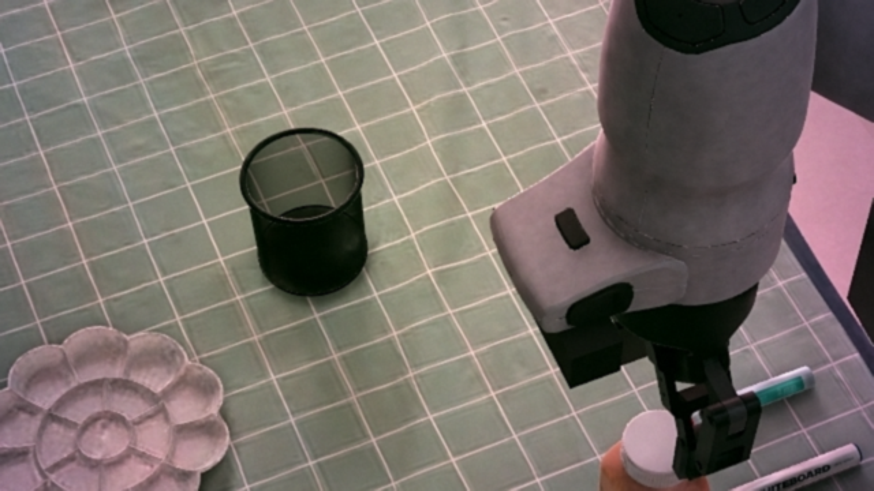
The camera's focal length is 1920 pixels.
length the black mesh pen holder near column 298, row 199 please
Measure in m. Tell me briefly.
=> close to 0.13 m
Compute the depth of the black mesh pen holder near column 298, row 199 in camera coordinates. Measure in m. Tell me briefly.
=> I'd estimate 1.48 m.
From this photo, how wide is the black mesh pen holder near column 298, row 199 in m? Tell me briefly.
=> Maybe 0.08 m.
